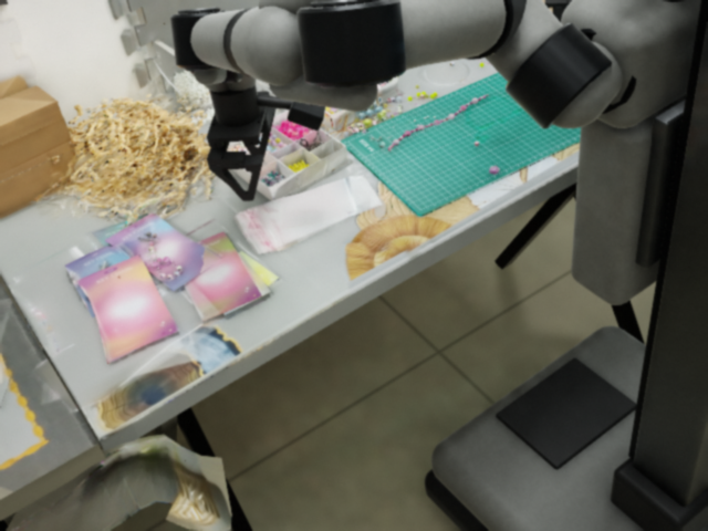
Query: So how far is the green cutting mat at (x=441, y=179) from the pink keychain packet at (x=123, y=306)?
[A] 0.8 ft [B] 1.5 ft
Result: [B] 1.5 ft
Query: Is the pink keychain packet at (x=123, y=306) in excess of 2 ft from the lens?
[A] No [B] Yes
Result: [B] Yes
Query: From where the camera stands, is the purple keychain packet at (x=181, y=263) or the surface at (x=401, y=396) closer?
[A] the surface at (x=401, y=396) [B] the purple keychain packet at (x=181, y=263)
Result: [B] the purple keychain packet at (x=181, y=263)
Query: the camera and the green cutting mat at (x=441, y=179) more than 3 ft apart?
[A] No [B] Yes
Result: [B] Yes
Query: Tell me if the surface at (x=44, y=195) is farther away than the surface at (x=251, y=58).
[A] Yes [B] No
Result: [A] Yes
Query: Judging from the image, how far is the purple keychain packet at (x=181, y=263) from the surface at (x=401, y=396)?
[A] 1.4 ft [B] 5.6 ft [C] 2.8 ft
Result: [C] 2.8 ft
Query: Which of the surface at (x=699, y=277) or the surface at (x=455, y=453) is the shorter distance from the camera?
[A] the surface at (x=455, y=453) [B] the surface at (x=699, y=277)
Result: [B] the surface at (x=699, y=277)
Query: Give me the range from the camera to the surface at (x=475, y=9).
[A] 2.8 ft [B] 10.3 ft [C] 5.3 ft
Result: [A] 2.8 ft
